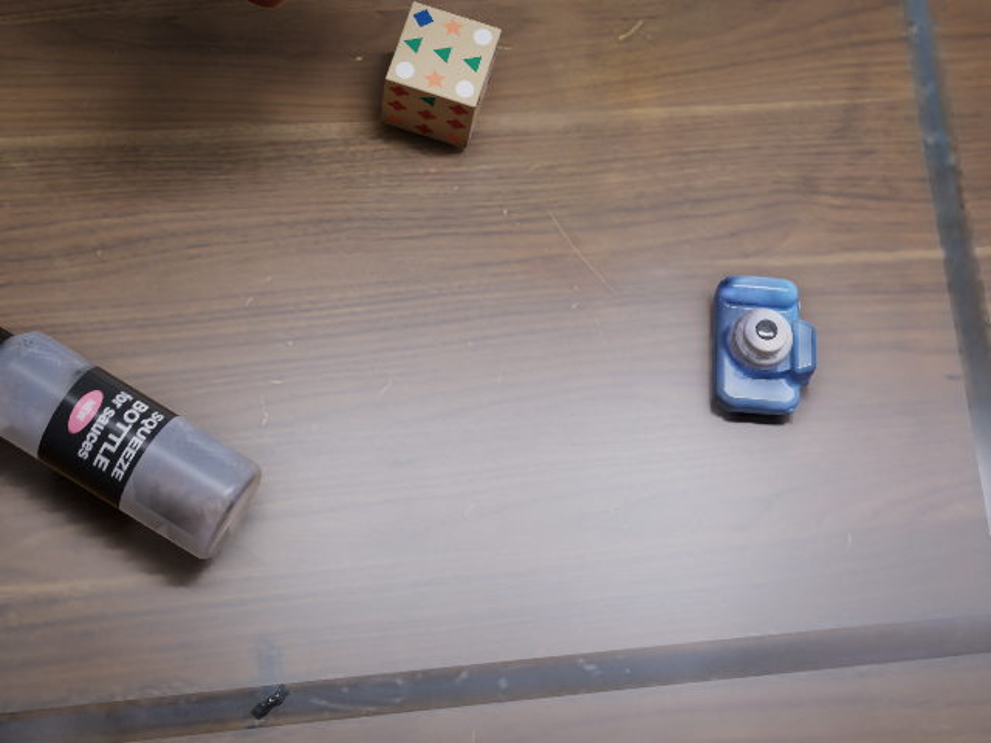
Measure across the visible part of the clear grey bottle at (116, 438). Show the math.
True size ≈ 6.1 cm
Edge pixels: (86, 489), (143, 394)
Size in pixels = √((143 − 86)² + (489 − 394)²) = 111 px
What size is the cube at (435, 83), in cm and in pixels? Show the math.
True size ≈ 7.7 cm
Edge pixels: (419, 132), (458, 15)
Size in pixels = √((458 − 419)² + (132 − 15)²) = 123 px
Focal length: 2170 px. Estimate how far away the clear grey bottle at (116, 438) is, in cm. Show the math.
Distance from the camera = focal length × true size / size in pixels = 2170 × 6.1 / 111 = 119.3 cm
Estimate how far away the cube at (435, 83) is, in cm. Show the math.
Distance from the camera = focal length × true size / size in pixels = 2170 × 7.7 / 123 = 135.8 cm
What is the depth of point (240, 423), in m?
1.269
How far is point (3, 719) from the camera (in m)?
1.194
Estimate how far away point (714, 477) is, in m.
1.289
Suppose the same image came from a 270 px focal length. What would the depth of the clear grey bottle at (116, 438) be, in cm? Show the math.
Distance from the camera = focal length × true size / size in pixels = 270 × 6.1 / 111 = 14.8 cm
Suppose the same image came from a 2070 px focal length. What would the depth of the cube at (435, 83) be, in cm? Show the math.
Distance from the camera = focal length × true size / size in pixels = 2070 × 7.7 / 123 = 129.6 cm
